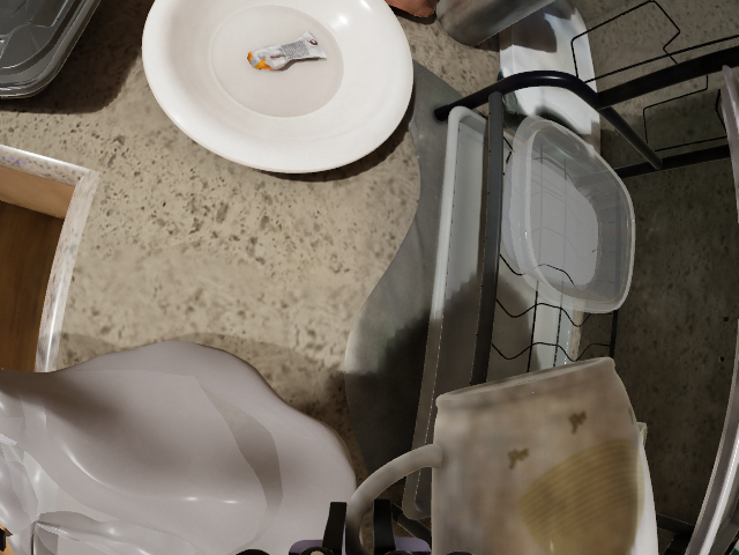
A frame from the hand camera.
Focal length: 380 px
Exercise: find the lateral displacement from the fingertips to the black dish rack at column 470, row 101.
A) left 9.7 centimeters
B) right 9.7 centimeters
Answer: B
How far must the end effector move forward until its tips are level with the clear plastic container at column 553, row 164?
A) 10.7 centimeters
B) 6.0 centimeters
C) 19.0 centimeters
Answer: C
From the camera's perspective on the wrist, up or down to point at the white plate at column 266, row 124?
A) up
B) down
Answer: A
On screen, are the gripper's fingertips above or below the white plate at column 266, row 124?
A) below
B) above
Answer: A
